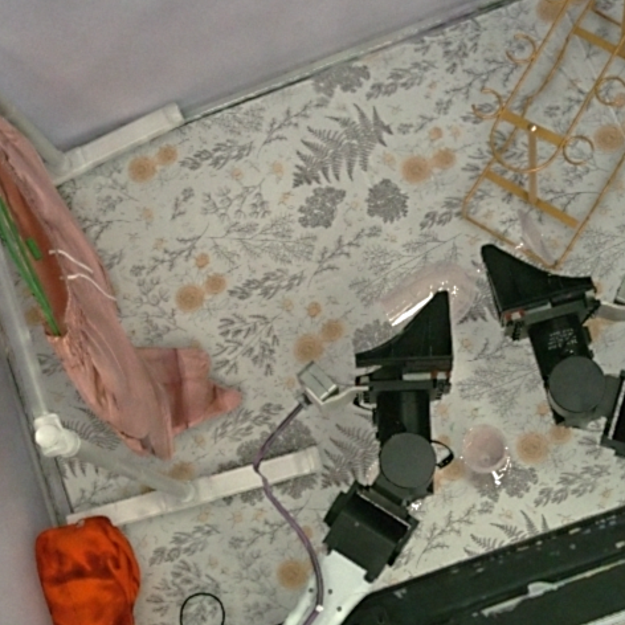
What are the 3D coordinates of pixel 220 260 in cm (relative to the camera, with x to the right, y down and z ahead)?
(-12.8, -7.3, 198.1)

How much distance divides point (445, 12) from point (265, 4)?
0.318 metres

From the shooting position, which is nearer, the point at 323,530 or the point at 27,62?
the point at 27,62

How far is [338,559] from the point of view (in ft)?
4.711

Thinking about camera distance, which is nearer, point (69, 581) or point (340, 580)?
point (340, 580)

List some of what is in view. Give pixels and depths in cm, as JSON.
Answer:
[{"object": "pipe garment stand", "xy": [25, 354], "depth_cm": 140.7}, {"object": "translucent pink wine glass", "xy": [476, 457], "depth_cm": 178.0}, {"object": "green hanger", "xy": [0, 207], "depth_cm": 157.4}, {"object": "gold metal rack", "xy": [571, 223], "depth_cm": 188.0}]

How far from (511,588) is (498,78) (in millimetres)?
696

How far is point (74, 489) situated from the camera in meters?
1.943

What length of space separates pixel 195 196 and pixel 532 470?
602 mm

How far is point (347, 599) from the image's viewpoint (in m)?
1.428

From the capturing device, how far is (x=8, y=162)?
1656mm

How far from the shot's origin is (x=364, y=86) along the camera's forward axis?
200.5 cm

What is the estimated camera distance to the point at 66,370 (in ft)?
5.075

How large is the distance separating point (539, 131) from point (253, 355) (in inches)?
21.32

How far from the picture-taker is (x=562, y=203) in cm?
193.6

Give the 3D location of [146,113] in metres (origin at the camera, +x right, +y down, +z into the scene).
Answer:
(-0.237, -0.283, 2.025)

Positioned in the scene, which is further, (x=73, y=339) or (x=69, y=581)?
(x=69, y=581)

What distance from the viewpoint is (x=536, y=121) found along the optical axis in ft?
6.442
